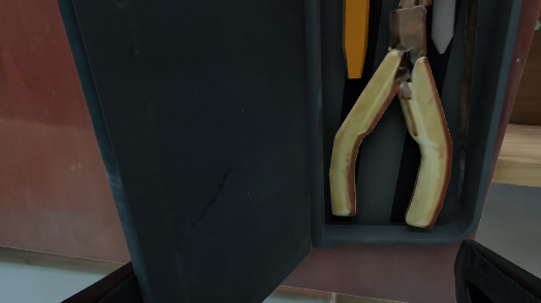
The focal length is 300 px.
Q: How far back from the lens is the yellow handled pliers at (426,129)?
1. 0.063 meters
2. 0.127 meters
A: 2. 0.127 meters
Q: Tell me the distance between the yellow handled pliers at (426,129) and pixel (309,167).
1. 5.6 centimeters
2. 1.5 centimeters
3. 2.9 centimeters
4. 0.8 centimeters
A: 1. 5.6 centimeters
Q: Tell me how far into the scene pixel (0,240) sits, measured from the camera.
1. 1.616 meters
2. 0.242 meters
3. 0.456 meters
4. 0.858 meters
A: 2. 0.242 meters
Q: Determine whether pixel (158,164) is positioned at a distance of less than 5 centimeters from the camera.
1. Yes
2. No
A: 2. No
